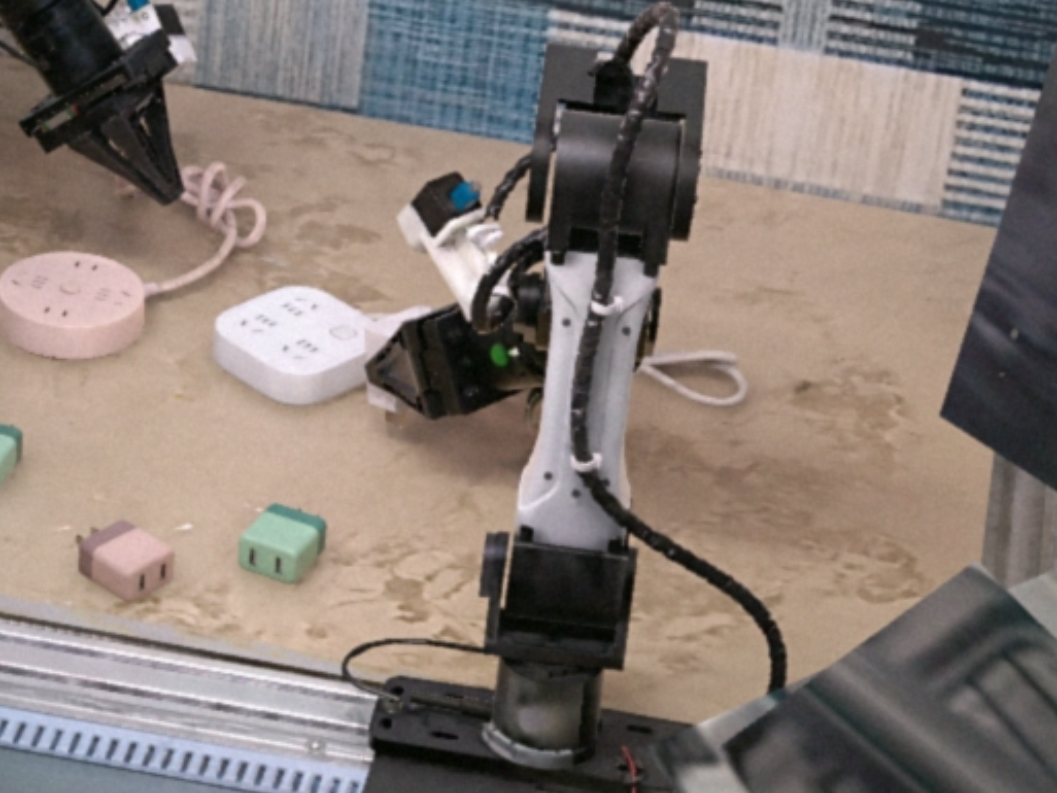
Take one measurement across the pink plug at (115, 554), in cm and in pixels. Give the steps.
Real size ≈ 5.5 cm
Edges: (88, 537), (163, 584)
Apparent size = √((163 - 88)² + (584 - 537)²) = 89 px
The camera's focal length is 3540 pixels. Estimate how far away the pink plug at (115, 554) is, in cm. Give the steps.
Depth = focal length × real size / apparent size = 3540 × 5.5 / 89 = 218.8 cm
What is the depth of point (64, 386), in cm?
237.8
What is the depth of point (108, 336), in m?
2.402
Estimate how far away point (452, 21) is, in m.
2.742
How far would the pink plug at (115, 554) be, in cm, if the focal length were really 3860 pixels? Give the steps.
Depth = focal length × real size / apparent size = 3860 × 5.5 / 89 = 238.5 cm
